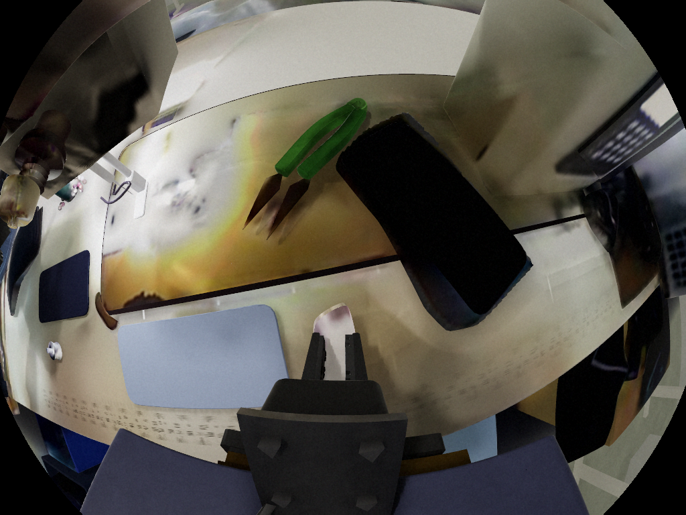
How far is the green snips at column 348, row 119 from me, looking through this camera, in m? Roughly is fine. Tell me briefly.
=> 0.18 metres or so.
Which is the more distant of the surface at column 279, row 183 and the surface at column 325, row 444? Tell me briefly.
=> Looks like the surface at column 279, row 183.
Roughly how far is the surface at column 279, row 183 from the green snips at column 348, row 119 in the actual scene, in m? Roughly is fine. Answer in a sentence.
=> My estimate is 0.07 metres.
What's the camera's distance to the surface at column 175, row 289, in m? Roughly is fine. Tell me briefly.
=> Estimated at 0.16 metres.
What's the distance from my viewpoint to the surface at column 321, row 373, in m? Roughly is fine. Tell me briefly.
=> Roughly 0.10 metres.
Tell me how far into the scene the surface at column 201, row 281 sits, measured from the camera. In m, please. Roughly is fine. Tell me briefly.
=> Looks like 0.16 metres.
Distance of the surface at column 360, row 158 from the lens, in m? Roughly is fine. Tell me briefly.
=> Roughly 0.17 metres from the viewpoint.
